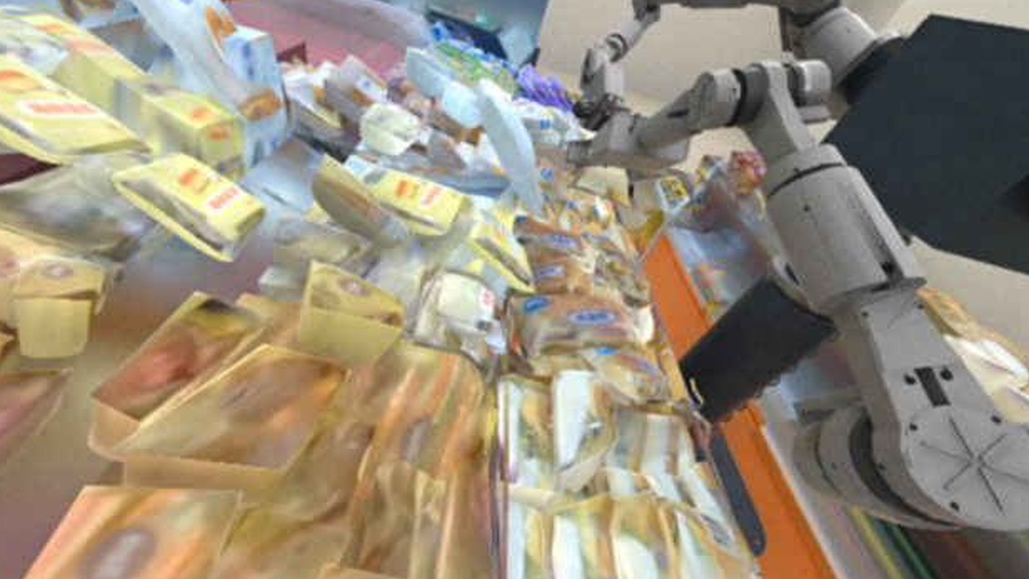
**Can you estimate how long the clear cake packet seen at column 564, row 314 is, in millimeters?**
149mm

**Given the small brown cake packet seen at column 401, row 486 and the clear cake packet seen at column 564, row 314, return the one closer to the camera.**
The small brown cake packet

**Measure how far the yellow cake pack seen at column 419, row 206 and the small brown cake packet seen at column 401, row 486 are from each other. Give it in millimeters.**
242mm

